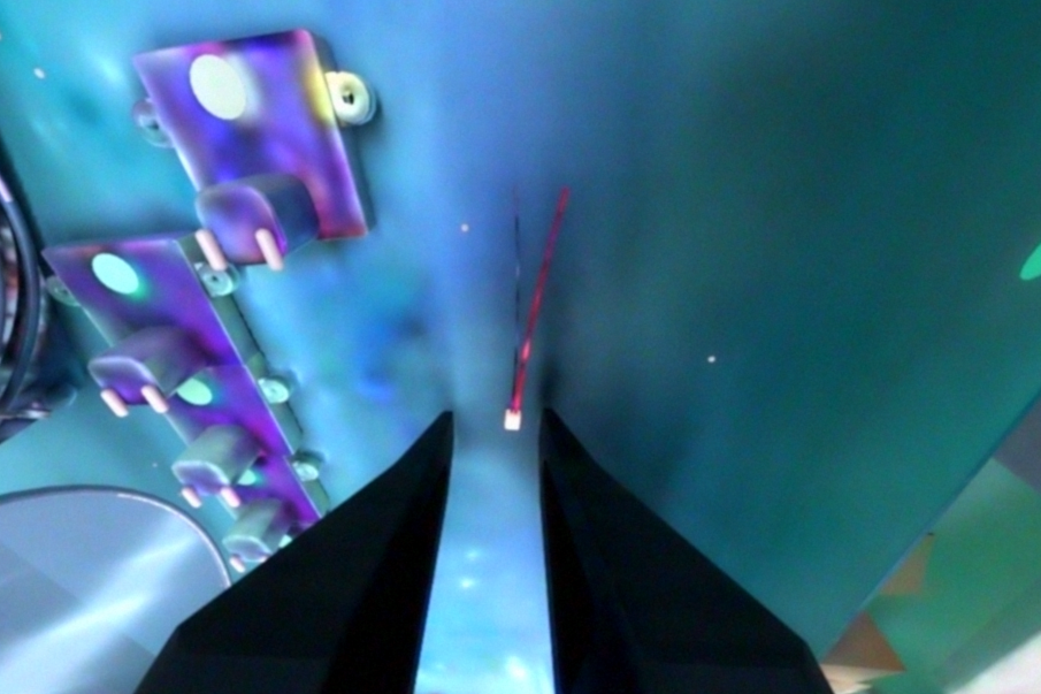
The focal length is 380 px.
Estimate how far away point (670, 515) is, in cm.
14.6
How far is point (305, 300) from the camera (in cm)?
10.3
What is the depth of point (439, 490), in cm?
10.1
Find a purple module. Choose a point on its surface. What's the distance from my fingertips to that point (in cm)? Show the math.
Where the fingertips would meet: pixel (496, 426), depth ≈ 11.6 cm
Purple module: pixel (299, 175), depth ≈ 7.8 cm
Forward = object depth − fingertip depth = 7.8 − 11.6 = -3.8 cm
Right of the fingertips ≈ -4.0 cm
Down from the fingertips ≈ -6.0 cm
Total distance = √(forward² + right² + down²) = √((-3.8)² + (-4.0)² + (-6.0)²) = 8.2 cm
